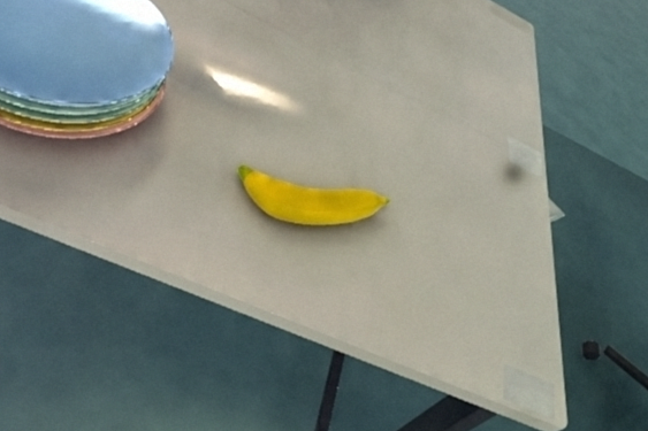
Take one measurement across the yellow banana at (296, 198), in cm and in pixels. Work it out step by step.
Real size ~ 13.0 cm
Edges: (246, 188), (371, 214)
Size in the image = sqrt((371 - 246)**2 + (214 - 188)**2) = 128 px
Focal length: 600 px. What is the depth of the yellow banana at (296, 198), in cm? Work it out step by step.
Depth = focal length * real size / size in the image = 600 * 13.0 / 128 = 60.9 cm
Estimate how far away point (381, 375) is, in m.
1.46
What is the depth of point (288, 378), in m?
1.34
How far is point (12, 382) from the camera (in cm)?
109.7
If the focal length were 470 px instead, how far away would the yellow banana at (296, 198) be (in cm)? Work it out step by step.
Depth = focal length * real size / size in the image = 470 * 13.0 / 128 = 47.7 cm
